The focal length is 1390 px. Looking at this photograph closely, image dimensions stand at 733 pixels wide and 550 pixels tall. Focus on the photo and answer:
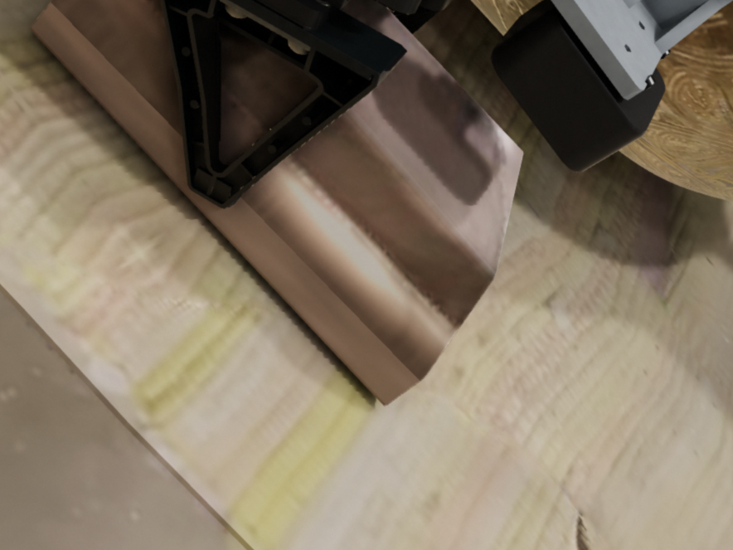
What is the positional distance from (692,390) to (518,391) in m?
0.115

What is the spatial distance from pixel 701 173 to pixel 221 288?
0.205 meters

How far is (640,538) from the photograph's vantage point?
1.605 feet

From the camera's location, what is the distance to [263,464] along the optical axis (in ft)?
1.271

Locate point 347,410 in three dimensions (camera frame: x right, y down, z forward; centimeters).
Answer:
(-0.6, 4.1, 42.3)

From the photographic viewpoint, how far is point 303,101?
0.370 m

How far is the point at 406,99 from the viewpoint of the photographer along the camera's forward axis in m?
0.410

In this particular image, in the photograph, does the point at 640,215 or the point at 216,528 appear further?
the point at 640,215

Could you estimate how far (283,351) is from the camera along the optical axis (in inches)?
16.45

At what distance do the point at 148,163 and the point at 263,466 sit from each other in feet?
0.331

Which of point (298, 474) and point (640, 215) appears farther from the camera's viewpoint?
point (640, 215)

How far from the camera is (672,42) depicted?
38.3cm

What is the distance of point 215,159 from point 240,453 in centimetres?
8.6

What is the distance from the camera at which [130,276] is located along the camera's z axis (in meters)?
0.392

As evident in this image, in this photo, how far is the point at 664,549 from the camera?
1.626 feet

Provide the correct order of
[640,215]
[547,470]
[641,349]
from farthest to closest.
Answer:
1. [640,215]
2. [641,349]
3. [547,470]

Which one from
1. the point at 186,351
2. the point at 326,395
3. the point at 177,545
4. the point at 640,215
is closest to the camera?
the point at 177,545

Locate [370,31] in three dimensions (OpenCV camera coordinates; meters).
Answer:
(0.001, -0.064, 0.366)

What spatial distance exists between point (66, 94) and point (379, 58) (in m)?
0.109

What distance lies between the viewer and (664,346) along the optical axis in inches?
22.57

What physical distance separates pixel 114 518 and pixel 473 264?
122 millimetres

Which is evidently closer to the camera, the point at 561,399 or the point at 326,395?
the point at 326,395

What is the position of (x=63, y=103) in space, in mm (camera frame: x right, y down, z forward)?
(-90, -51, 411)
